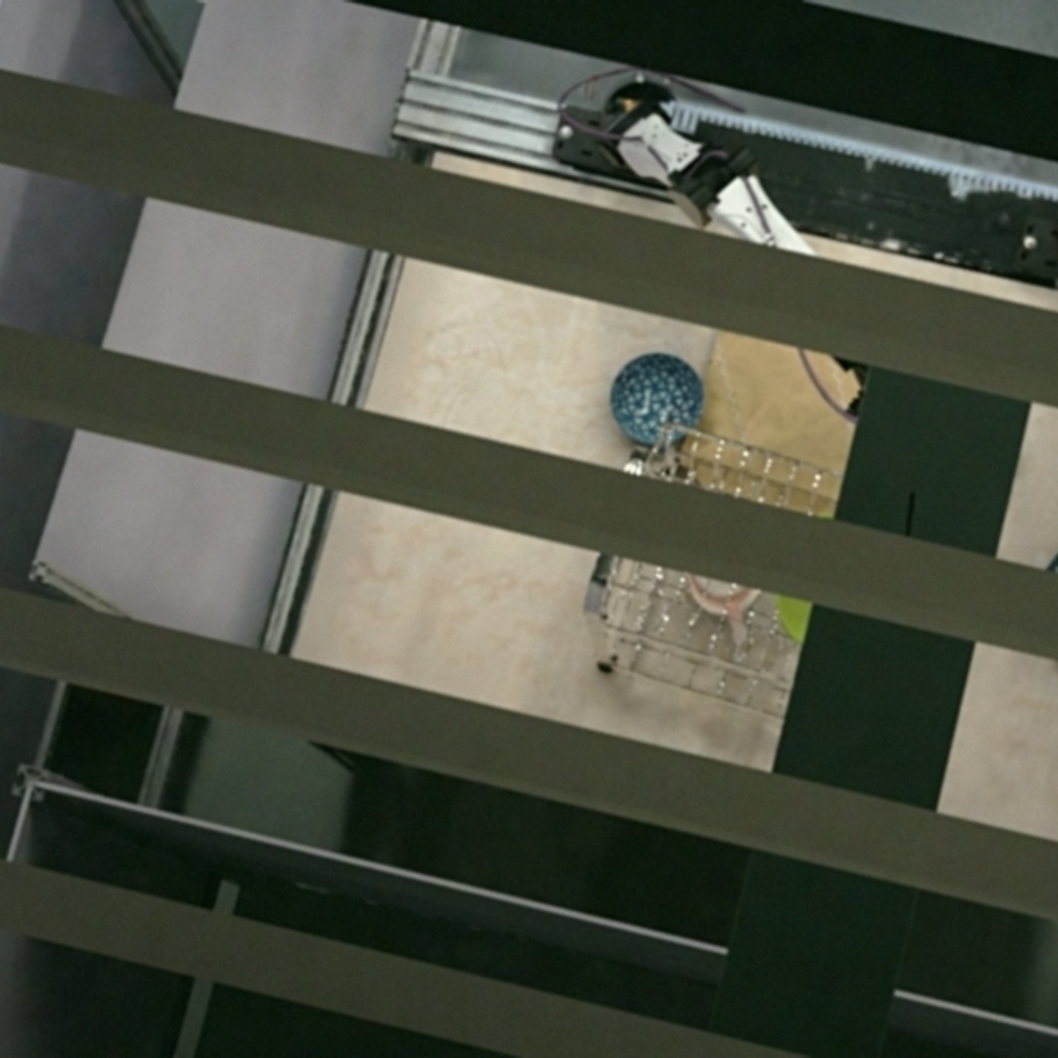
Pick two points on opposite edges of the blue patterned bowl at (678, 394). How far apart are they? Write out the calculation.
Actual size ≈ 11.8 cm
Edge pixels: (613, 415), (699, 376)
Apparent size = √((699 - 613)² + (415 - 376)²) = 94 px
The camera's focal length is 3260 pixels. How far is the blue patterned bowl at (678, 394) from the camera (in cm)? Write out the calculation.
Depth = focal length · actual size / apparent size = 3260 · 11.8 / 94 = 409.2 cm
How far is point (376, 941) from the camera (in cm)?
402.7
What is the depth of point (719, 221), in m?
3.774
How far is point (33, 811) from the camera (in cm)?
316.7
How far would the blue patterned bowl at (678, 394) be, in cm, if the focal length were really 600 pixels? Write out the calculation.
Depth = focal length · actual size / apparent size = 600 · 11.8 / 94 = 75.3 cm
